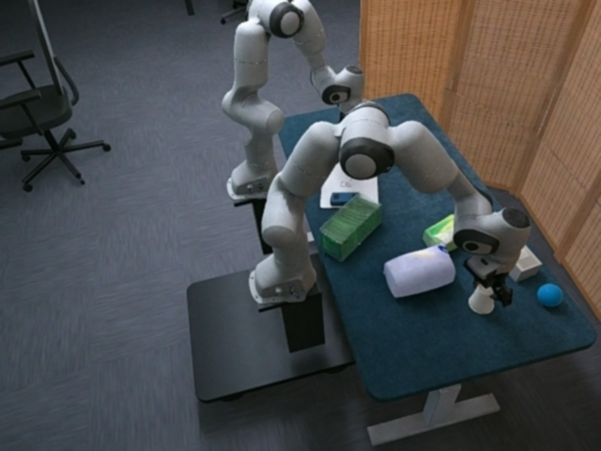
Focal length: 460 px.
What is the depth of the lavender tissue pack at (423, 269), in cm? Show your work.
True span ≈ 21.1 cm
Edges: (386, 281), (452, 261)
Span in pixels = √((452 - 386)² + (281 - 261)²) = 69 px
Depth = focal length × true span / span in pixels = 460 × 21.1 / 69 = 140.7 cm
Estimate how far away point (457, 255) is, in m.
1.56
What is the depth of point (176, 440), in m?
1.96
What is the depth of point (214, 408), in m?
2.04
